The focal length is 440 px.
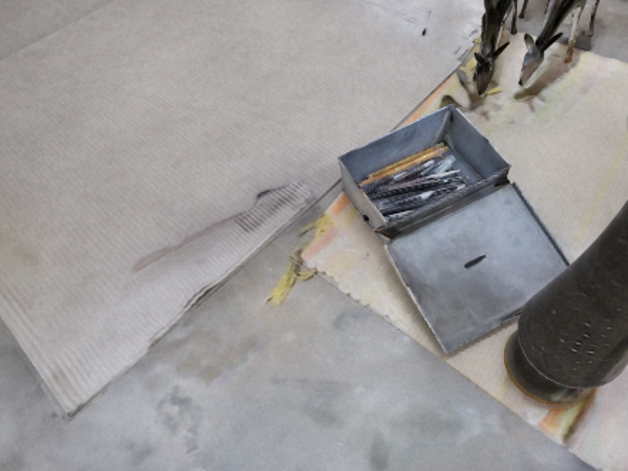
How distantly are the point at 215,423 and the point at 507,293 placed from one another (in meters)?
0.361

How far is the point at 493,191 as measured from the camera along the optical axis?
1.786 feet

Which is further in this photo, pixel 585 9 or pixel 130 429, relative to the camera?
pixel 585 9

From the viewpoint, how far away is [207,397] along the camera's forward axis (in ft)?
1.688

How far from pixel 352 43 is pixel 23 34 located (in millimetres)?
724

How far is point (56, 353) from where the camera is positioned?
56.8 centimetres

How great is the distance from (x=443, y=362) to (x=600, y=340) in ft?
0.659

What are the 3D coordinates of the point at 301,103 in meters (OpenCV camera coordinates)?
(-0.020, -0.223, 0.745)

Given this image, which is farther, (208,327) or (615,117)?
(615,117)

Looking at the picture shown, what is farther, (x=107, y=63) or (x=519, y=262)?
(x=107, y=63)

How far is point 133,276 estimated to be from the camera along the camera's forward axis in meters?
0.610

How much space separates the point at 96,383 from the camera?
539 millimetres

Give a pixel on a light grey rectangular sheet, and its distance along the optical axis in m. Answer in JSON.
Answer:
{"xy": [44, 151], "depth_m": 0.773}

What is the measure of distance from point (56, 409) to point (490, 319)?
0.510 metres

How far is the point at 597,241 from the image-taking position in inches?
11.24

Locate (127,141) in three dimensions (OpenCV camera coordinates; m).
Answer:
(-0.306, -0.156, 0.756)

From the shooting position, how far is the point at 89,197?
0.701 metres

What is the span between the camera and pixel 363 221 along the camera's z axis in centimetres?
60.3
